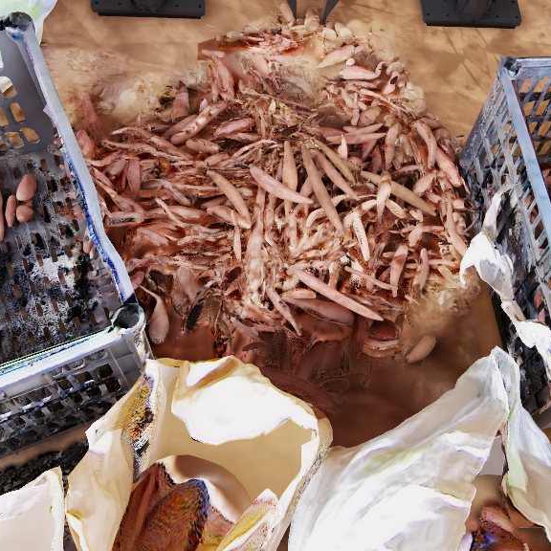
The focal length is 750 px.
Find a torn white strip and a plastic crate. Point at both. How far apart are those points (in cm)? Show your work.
Torn white strip: at (501, 274), depth ~ 100.9 cm
Plastic crate: at (35, 101), depth ~ 110.7 cm
Difference across the image ~ 72.2 cm
Depth difference = 110.7 - 100.9 = 9.8 cm
Total distance = sqrt(difference across the image**2 + depth difference**2) = sqrt(72.2**2 + 9.8**2) = 72.9 cm
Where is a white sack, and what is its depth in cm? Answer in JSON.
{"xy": [454, 444], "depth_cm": 85.5}
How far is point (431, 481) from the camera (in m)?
0.811
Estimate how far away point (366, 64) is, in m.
1.384
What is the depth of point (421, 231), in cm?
120.3
